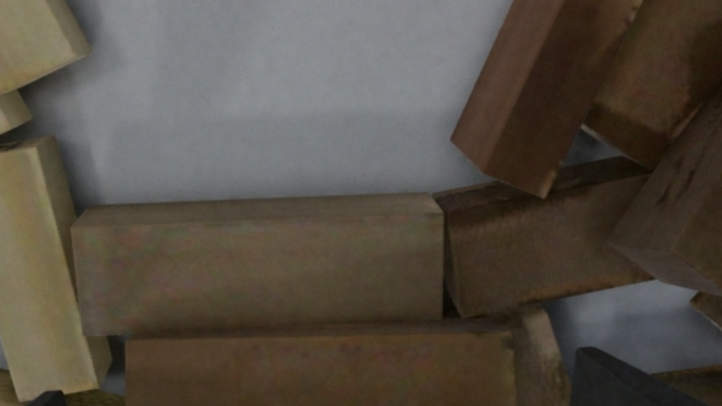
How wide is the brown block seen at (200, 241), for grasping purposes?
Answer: approx. 25 millimeters
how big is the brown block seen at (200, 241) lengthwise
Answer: approx. 70 millimeters
